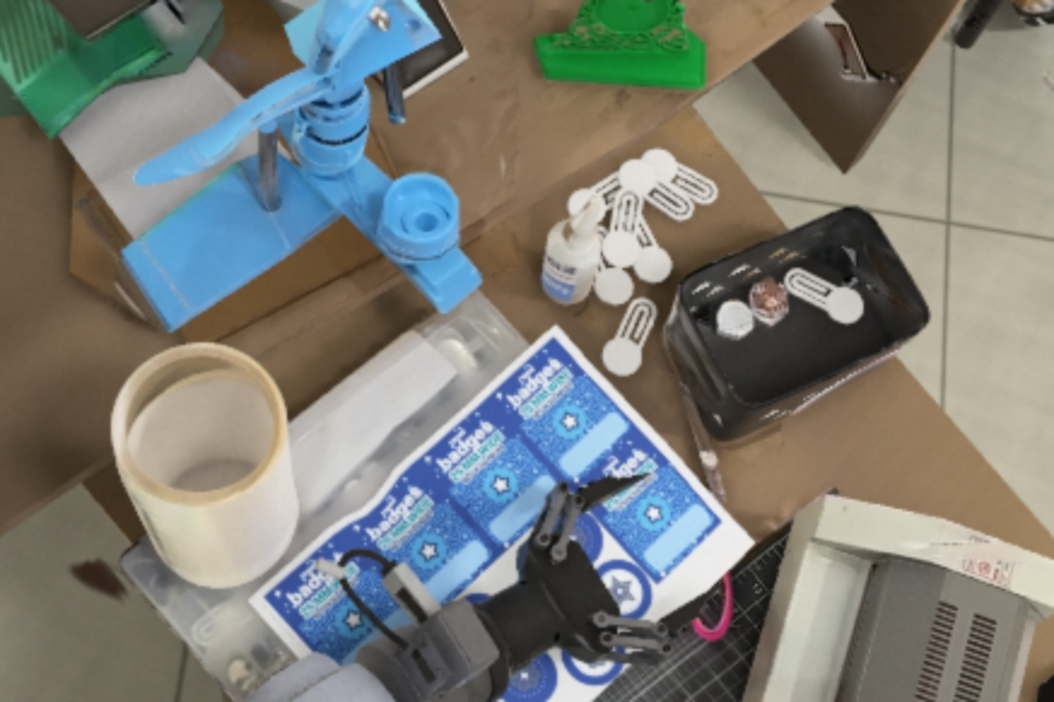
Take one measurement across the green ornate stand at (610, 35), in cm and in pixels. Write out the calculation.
Real span: about 12.9 cm
Opposite edges: (540, 67), (683, 4)
Span in the image = sqrt((683 - 540)^2 + (67 - 4)^2) = 156 px
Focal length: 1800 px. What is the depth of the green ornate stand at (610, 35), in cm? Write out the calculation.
Distance from the camera = focal length * real span / span in the image = 1800 * 12.9 / 156 = 148.8 cm
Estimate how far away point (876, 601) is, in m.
1.29
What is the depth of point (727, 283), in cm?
140.8
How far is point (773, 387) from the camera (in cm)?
142.1
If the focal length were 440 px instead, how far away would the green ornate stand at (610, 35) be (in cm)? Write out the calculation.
Distance from the camera = focal length * real span / span in the image = 440 * 12.9 / 156 = 36.4 cm
